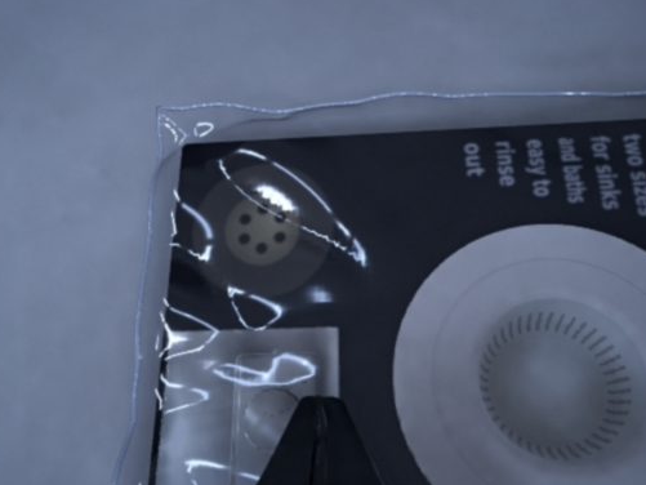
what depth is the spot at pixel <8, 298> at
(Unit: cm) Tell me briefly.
Looks like 14.4 centimeters.
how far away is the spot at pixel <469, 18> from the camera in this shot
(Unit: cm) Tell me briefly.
The depth is 17.4 centimeters.
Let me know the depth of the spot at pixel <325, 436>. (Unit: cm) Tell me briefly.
Close to 8.0 centimeters.
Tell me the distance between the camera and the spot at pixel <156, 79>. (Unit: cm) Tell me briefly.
16.8 centimeters or so.
